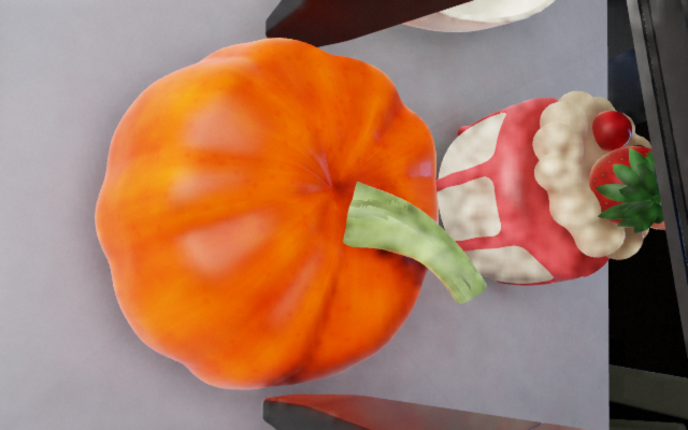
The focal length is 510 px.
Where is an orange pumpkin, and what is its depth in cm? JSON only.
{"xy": [291, 203], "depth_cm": 9.1}
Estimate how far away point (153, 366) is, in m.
0.128
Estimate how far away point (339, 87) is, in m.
0.105
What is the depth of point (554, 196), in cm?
15.7
